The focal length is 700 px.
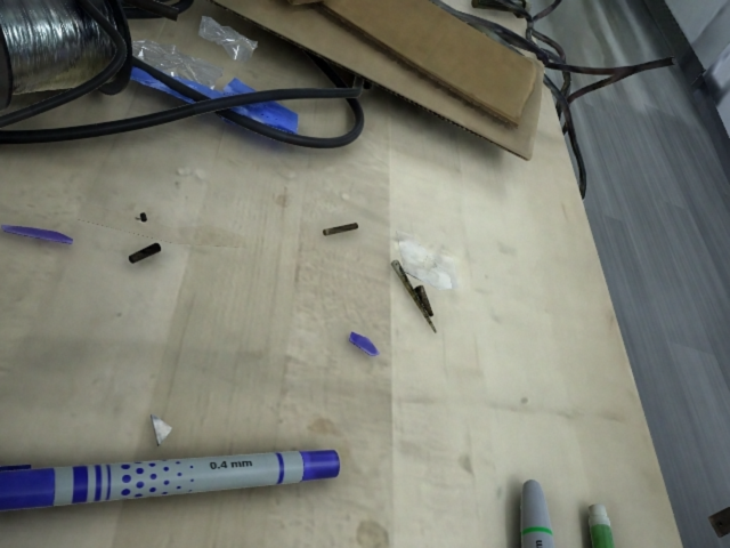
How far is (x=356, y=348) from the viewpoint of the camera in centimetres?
29.7

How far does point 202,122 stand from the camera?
0.351m

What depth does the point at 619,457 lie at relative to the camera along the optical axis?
0.318 metres

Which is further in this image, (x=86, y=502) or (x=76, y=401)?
(x=76, y=401)

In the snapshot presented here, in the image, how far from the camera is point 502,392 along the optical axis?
1.033 ft

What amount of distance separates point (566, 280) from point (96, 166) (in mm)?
249

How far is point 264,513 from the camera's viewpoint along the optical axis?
23.5 cm

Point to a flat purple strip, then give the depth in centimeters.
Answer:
(37,234), 26.7 centimeters

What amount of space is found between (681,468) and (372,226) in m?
1.636

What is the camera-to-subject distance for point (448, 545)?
0.836 ft

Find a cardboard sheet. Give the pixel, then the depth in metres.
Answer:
(416, 45), 0.427 metres

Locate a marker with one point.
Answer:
(288, 465)

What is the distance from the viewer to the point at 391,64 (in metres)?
0.418

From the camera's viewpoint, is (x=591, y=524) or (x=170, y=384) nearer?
(x=170, y=384)

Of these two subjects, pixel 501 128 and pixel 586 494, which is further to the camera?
pixel 501 128

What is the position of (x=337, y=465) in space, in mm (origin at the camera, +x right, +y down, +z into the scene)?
(-10, 67, 246)

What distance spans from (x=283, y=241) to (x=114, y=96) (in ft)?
0.363

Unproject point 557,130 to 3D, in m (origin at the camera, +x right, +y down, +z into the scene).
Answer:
(0.138, -0.102, 0.501)

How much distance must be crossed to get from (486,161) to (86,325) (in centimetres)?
26.9

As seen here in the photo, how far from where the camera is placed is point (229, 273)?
296mm
